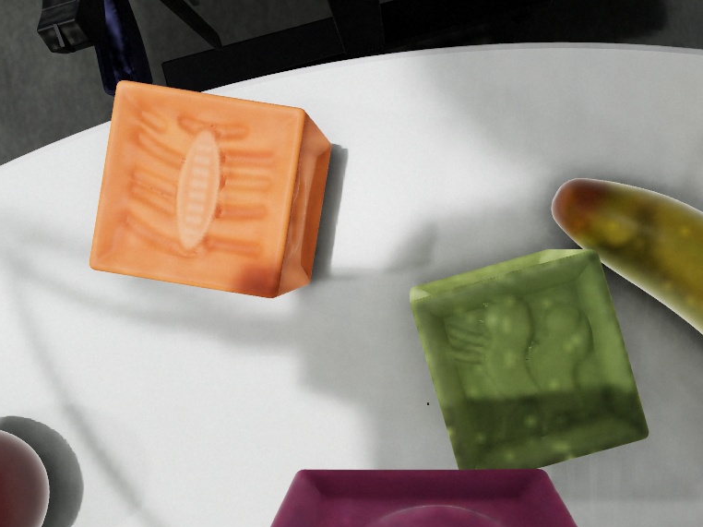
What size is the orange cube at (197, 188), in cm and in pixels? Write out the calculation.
Physical size ≈ 7.3 cm
Edges: (102, 174), (321, 208)
Apparent size = √((321 - 102)² + (208 - 174)²) = 222 px
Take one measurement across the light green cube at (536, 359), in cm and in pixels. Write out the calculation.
Physical size ≈ 5.3 cm
Edges: (435, 388), (622, 336)
Apparent size = √((622 - 435)² + (388 - 336)²) = 194 px
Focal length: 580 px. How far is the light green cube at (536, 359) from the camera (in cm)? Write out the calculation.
Distance from the camera = focal length × physical size / apparent size = 580 × 5.3 / 194 = 15.8 cm
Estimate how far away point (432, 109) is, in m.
0.21
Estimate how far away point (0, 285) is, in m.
0.21
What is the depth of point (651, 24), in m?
0.95
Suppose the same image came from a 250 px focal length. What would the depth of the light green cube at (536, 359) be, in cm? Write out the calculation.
Distance from the camera = focal length × physical size / apparent size = 250 × 5.3 / 194 = 6.8 cm
